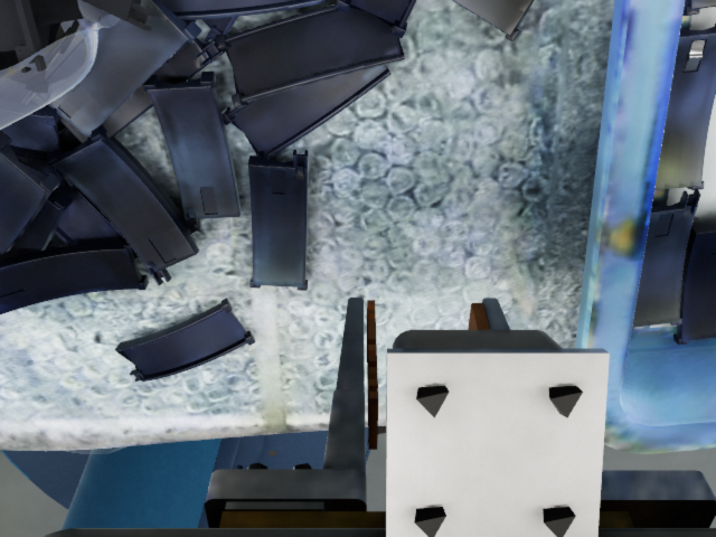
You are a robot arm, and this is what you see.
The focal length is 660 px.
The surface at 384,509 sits 1439 millimeters from the camera.
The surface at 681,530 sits 97 millimeters from the camera.
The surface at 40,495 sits 1410 millimeters from the camera.
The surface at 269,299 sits 256 millimeters from the camera.
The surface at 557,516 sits 82 millimeters from the camera.
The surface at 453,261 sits 247 millimeters from the camera.
